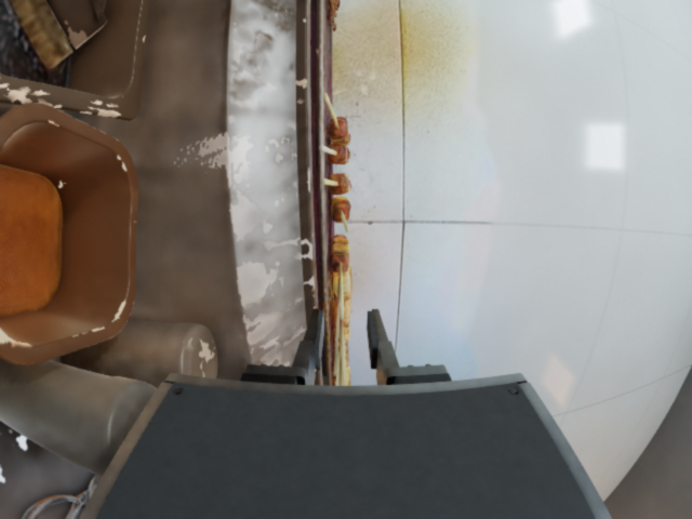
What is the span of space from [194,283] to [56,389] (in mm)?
139

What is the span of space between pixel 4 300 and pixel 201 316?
0.161m

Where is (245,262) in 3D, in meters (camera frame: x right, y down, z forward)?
(-0.076, 0.002, 0.231)

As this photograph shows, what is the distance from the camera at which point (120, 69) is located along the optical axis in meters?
0.158

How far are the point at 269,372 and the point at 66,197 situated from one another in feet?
0.692

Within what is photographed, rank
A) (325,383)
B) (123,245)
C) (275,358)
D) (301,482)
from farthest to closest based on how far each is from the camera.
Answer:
(325,383)
(275,358)
(123,245)
(301,482)

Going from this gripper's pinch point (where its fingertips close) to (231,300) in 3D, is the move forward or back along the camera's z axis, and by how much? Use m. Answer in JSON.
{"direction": "forward", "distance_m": 0.032}

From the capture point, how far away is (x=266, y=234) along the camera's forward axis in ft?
0.795

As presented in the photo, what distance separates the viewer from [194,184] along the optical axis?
20.8 centimetres

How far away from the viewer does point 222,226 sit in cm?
21.6

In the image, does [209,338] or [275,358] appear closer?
[209,338]

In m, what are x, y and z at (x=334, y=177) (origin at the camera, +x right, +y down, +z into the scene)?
(-0.012, -0.085, 0.320)

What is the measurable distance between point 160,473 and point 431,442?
8.5cm

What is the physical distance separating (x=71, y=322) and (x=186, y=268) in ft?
0.336

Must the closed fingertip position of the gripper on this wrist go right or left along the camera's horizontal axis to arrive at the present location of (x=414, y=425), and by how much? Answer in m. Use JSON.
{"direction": "right", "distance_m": 0.023}

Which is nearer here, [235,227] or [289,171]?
[235,227]

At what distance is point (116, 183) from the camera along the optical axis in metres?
0.174

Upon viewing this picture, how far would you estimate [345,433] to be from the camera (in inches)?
3.55

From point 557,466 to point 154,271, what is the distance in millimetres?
284

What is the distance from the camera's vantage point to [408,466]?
0.077 meters

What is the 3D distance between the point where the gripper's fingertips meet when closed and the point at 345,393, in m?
0.093

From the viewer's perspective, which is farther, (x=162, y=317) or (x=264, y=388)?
(x=162, y=317)

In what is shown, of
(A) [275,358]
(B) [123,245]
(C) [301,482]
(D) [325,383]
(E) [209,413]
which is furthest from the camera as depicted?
(D) [325,383]

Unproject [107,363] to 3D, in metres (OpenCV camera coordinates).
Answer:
(-0.178, 0.078, 0.178)

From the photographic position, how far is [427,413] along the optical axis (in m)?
0.097

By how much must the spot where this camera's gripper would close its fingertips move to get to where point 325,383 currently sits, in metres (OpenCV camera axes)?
(-0.038, 0.194, 0.359)

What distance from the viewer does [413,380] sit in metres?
0.119
